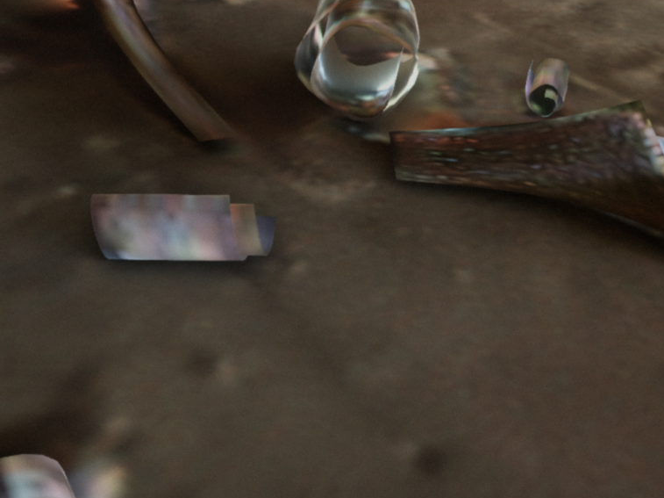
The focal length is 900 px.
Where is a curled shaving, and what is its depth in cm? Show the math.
Position in the image: (347, 97)
Edge pixels: (311, 23), (418, 74)
Span in the image = √((418 − 311)² + (74 − 23)²) = 119 px
True span ≈ 2.0 cm
Distance = focal length × true span / span in the image = 900 × 2.0 / 119 = 15.1 cm
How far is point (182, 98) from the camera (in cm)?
15.4
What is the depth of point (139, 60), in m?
0.158
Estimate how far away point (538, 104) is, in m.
0.172
